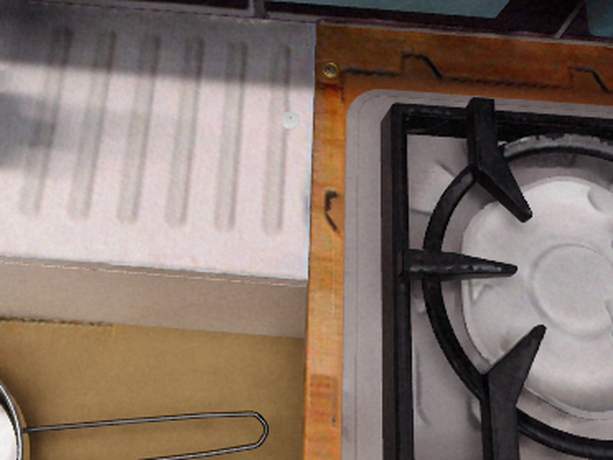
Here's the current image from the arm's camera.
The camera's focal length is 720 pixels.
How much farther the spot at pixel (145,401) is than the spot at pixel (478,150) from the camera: 2.9 in.
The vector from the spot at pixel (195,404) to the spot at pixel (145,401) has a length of 0.9 in.
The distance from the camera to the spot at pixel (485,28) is 12.3 in.
